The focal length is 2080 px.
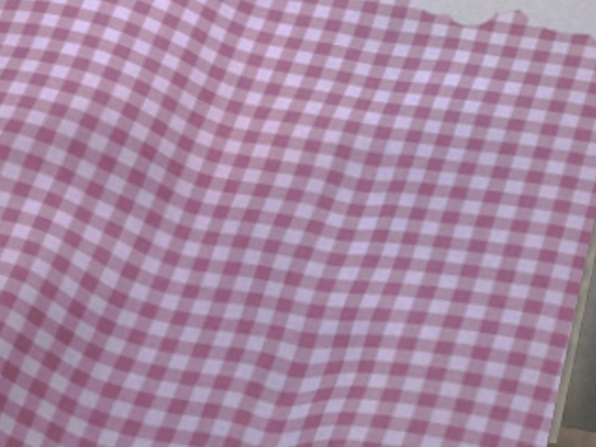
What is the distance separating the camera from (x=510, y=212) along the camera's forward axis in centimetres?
56.1

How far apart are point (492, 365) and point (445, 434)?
0.02 meters

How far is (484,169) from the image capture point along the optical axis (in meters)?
0.57

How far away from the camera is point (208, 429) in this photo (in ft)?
1.76

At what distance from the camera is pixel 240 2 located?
61.4 cm

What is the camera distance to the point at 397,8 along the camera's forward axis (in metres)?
0.61

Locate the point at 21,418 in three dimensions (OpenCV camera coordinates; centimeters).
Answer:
(-7.0, 4.9, 53.1)

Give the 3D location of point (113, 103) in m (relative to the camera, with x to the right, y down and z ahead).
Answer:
(-0.051, -0.033, 0.579)

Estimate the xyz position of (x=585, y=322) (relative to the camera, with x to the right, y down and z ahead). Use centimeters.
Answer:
(5.8, 2.0, 41.8)

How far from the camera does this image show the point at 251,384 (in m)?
0.54

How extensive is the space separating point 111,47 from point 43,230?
6.3 centimetres

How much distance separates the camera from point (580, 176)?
0.56m

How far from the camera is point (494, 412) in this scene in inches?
20.70

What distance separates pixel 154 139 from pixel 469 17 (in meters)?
0.10

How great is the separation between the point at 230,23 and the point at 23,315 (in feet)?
0.39

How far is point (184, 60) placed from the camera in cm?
59.6
